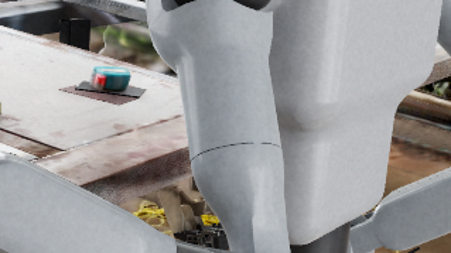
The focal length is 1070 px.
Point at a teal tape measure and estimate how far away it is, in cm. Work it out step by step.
Pixel: (101, 75)
Opposite edges: (89, 79), (129, 79)
Size in pixels = 129 - 89 = 40 px
True size ≈ 6.9 cm
Distance = focal length · true size / size in pixels = 1070 · 6.9 / 40 = 184.6 cm
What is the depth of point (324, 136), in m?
1.200
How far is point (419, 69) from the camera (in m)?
1.312
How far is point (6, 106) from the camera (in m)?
1.684
